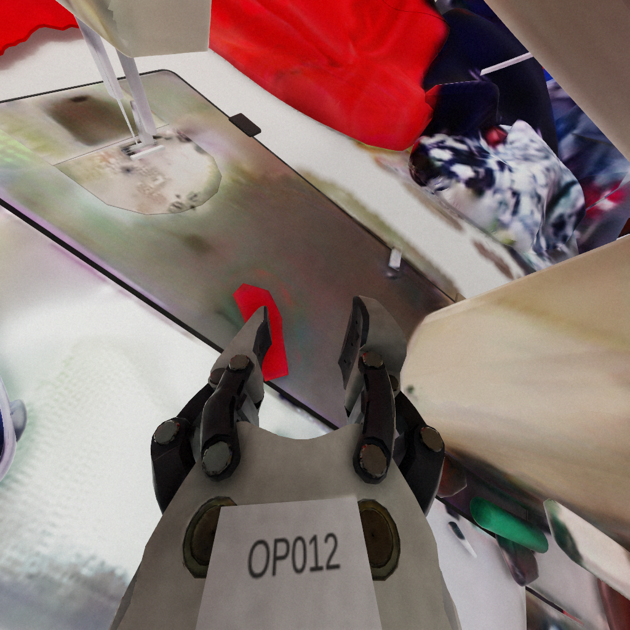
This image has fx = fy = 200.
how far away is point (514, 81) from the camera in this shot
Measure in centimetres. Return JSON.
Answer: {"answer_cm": 36.6}
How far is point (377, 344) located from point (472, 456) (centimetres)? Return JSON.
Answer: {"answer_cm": 12.4}
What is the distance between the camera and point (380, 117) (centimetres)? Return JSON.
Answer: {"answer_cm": 23.3}
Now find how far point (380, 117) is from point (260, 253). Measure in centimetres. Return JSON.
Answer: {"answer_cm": 23.7}
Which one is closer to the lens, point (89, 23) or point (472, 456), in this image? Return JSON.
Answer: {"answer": "point (89, 23)"}
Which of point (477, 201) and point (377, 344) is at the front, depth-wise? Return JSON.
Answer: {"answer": "point (377, 344)"}
